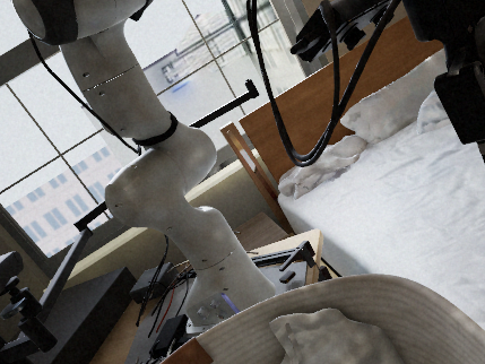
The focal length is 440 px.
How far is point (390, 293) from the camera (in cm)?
46.7
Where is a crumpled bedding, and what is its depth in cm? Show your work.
Pixel: (341, 159)
Edge pixels: (281, 192), (363, 139)
Size in the image = sqrt((363 - 281)**2 + (192 - 139)**2) = 98 px
Real size ~ 38.0 cm
Depth = focal length * real size / size in the image = 440 * 38.0 / 98 = 170.6 cm
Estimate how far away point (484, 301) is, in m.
0.820
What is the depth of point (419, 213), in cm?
117.7
